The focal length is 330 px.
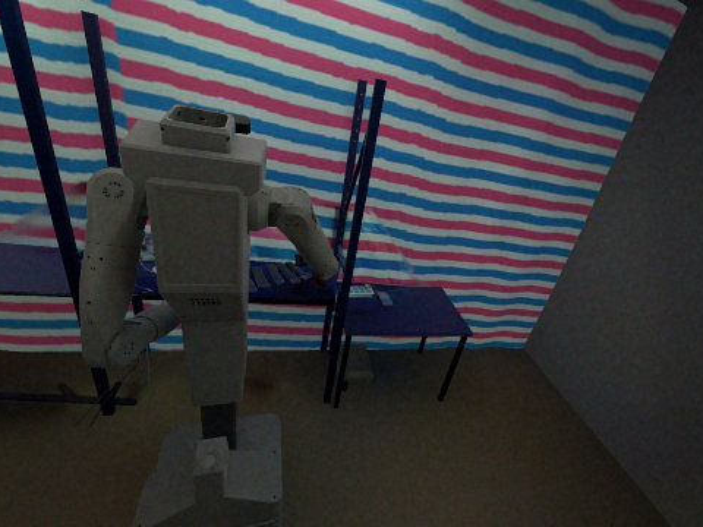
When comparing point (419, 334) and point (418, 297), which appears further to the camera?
point (418, 297)

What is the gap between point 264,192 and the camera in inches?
38.70

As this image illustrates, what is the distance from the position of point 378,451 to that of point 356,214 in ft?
4.483

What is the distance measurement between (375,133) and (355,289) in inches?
41.87

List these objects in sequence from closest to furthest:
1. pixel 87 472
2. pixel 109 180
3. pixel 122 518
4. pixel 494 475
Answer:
pixel 109 180 < pixel 122 518 < pixel 87 472 < pixel 494 475

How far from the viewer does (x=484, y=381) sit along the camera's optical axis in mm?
2455

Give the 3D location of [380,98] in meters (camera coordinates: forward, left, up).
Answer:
(1.321, -0.129, 0.672)

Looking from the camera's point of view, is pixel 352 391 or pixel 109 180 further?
pixel 352 391

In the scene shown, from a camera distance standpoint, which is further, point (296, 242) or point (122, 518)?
point (122, 518)

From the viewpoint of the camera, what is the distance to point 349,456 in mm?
1837

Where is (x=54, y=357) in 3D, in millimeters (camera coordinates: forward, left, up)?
(2244, 1773, -577)

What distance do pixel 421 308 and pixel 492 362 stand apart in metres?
1.091

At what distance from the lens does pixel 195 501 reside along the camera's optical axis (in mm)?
1168

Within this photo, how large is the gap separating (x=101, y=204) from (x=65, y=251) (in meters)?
0.798

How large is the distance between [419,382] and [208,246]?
2.001 m

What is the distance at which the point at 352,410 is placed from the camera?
82.79 inches

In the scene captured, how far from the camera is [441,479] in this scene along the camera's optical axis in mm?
1758

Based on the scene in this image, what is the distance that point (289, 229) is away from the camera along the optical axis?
3.458ft

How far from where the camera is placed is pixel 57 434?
1.826 metres

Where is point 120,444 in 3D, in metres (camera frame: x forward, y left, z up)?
(1.803, 1.132, -0.909)

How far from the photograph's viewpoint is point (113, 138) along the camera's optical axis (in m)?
1.742

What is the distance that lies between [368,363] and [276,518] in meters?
1.160

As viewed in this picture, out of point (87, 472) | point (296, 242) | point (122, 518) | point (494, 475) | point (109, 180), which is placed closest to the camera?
point (109, 180)
